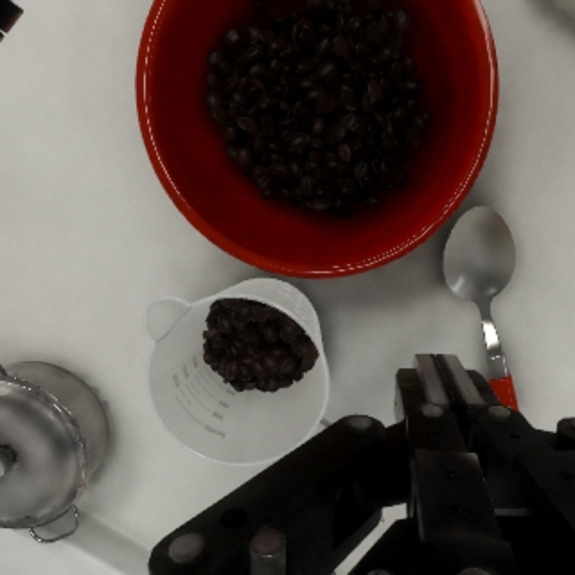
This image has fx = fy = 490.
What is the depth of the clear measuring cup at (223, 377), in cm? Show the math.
Real span ≈ 9.6 cm
Opposite edges: (147, 393), (324, 358)
Apparent span = √((324 − 147)² + (393 − 358)²) = 180 px
Distance from the camera = focal length × real span / apparent span = 490 × 9.6 / 180 = 26.1 cm
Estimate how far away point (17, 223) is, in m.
0.294
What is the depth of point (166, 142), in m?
0.232
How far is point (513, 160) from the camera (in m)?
0.278
